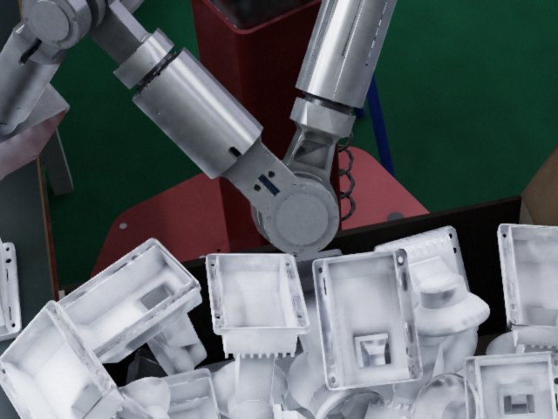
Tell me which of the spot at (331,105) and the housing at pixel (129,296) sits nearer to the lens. The spot at (331,105), it seems.
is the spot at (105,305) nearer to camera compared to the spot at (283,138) yes
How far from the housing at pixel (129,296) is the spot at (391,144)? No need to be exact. 4 feet
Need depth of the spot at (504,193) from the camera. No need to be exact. 8 feet, roughly.
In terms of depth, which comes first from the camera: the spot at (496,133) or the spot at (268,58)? The spot at (268,58) is nearer.
